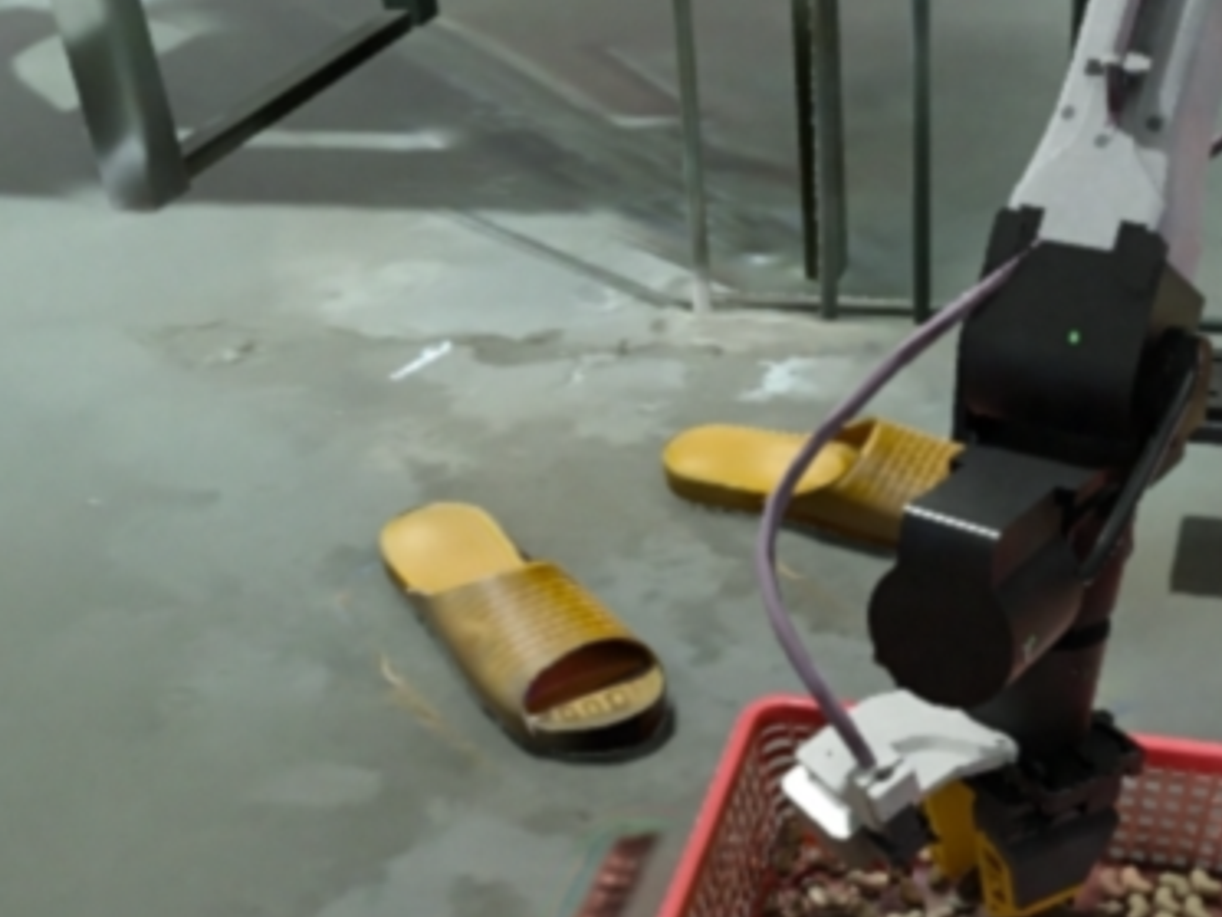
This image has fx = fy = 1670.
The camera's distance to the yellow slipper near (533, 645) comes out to 92.1 cm.
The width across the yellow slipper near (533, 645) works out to 8.7 cm.
